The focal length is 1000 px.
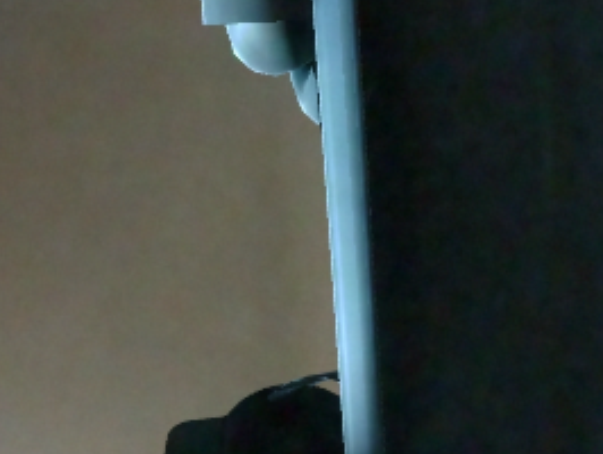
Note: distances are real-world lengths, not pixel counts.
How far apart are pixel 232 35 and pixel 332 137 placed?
0.012m

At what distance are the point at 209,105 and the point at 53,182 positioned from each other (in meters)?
0.107

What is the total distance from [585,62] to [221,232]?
0.536 metres

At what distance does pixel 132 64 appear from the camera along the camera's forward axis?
0.625 metres

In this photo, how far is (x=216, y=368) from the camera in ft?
2.029

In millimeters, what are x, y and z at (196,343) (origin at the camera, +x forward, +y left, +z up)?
(619, 64, -72)

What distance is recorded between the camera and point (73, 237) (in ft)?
2.054

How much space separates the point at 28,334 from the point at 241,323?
0.429 ft

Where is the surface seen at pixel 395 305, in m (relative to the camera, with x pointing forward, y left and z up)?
(0.093, -0.009, -0.007)

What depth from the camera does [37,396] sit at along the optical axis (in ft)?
2.054

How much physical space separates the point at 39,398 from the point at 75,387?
23 mm

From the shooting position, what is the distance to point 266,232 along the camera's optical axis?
618 mm

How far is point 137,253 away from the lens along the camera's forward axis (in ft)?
2.044

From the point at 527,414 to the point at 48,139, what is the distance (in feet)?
1.858

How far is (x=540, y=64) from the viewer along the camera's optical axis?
0.288 ft

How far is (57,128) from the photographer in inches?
24.72

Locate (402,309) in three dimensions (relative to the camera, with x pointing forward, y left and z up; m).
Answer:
(0.093, -0.009, -0.008)

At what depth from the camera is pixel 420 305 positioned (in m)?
0.093
